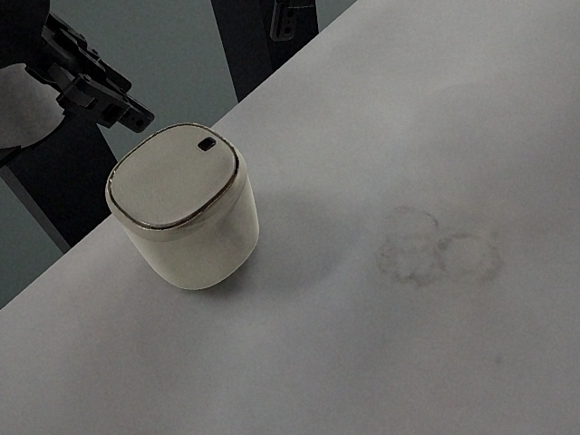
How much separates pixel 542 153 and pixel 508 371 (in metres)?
0.28

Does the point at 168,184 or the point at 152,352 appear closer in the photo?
the point at 168,184

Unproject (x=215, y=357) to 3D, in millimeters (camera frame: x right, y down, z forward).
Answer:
(-78, 146, 630)

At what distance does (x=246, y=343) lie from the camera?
0.63 metres

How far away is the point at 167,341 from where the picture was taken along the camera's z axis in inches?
25.51

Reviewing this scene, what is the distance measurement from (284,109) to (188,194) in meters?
0.29

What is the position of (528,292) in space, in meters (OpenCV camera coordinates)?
(0.248, 0.078, 0.627)

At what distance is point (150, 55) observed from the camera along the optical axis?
87.44 inches

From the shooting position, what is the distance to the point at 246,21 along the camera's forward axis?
3.665 ft

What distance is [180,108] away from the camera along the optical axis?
2.04 m

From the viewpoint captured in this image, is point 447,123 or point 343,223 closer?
point 343,223

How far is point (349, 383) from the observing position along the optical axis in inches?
23.44

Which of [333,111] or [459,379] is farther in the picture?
[333,111]

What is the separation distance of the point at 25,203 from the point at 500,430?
813 millimetres

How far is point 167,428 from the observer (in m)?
0.59

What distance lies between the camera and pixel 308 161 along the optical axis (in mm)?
769

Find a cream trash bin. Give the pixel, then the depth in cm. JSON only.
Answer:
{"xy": [171, 211], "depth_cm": 58.1}

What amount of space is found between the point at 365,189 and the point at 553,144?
23.5 centimetres
